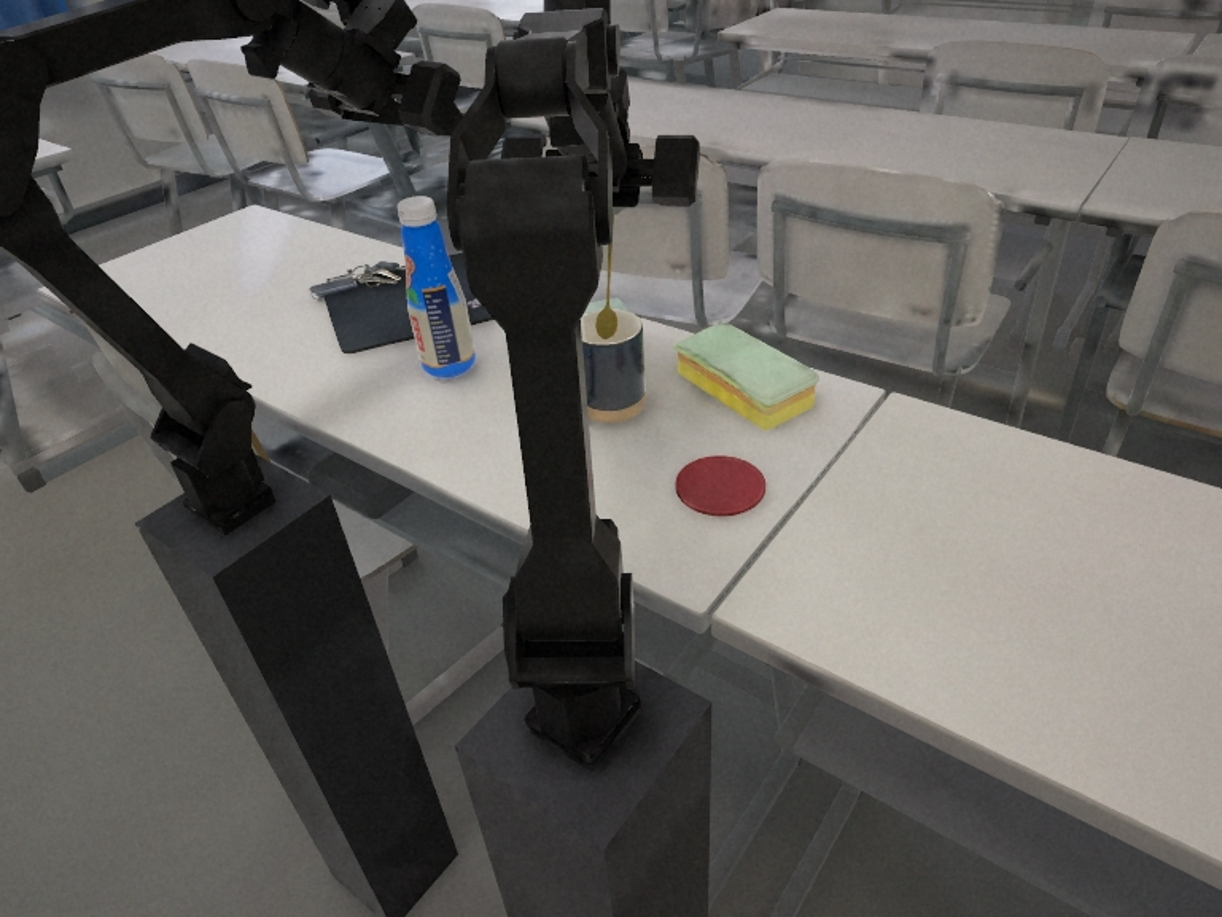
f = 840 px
I'm curious how wide the blue drink bottle at 451,343 is.
=> It's about 65 mm across.
Sanity check: how long is the blue drink bottle at 451,343 really?
=> Somewhere around 185 mm.
How long is the green-topped yellow block at 739,371 please?
=> Somewhere around 166 mm.
